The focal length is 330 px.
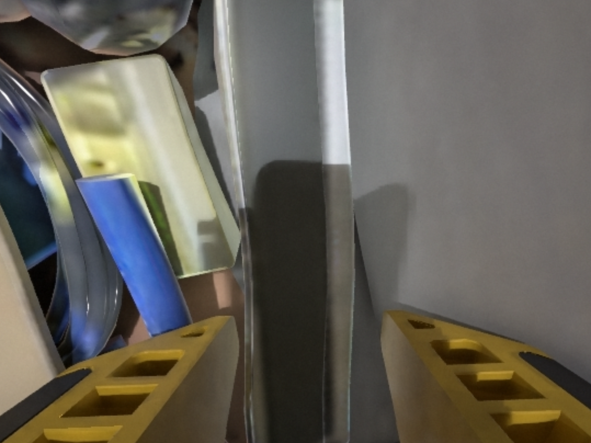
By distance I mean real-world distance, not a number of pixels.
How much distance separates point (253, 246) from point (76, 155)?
52mm

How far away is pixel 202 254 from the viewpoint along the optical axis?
0.096m

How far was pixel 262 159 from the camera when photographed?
0.258 feet

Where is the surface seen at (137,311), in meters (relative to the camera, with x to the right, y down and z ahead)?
(-0.053, 0.031, 0.117)

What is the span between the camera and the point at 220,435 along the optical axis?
0.081m

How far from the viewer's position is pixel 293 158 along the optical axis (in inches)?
3.14

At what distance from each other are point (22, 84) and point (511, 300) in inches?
5.01

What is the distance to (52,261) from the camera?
0.358ft

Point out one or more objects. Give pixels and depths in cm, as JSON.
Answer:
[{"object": "long grey box", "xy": [269, 45], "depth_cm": 7.6}]

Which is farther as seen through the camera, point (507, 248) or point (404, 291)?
point (404, 291)

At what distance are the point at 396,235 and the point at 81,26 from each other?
0.100 meters

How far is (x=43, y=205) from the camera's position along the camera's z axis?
99 mm

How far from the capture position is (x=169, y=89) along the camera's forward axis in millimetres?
86

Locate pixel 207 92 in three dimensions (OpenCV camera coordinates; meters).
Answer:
(-0.030, -0.045, 0.117)

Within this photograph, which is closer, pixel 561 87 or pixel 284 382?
pixel 561 87

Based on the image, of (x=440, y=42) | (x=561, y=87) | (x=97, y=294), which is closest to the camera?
(x=561, y=87)

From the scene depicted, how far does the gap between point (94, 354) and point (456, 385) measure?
0.321ft

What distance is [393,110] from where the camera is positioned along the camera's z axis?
0.305ft
